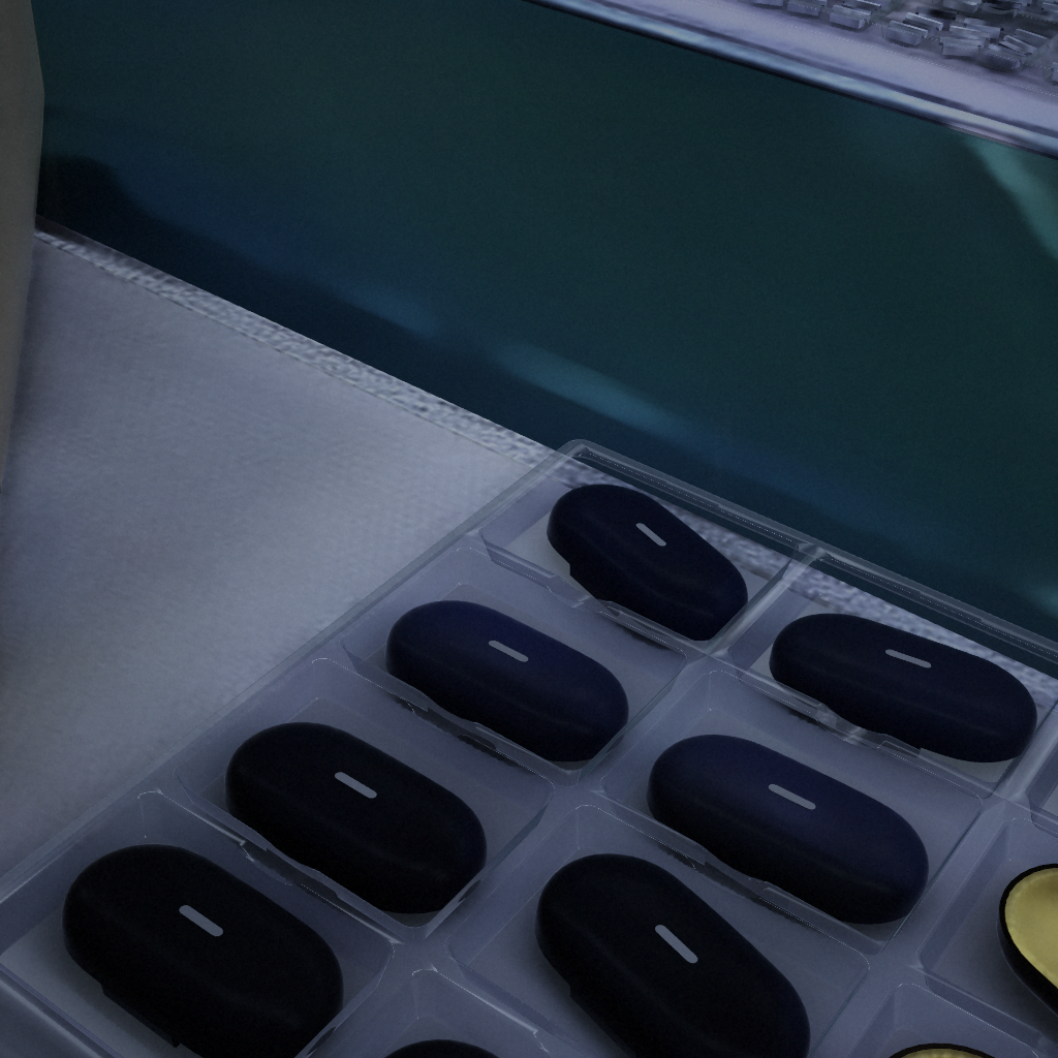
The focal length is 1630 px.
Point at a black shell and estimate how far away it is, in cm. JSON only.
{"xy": [629, 938], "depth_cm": 42.2}
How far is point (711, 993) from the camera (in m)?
0.410
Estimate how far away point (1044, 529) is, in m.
0.602
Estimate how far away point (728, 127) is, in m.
0.880
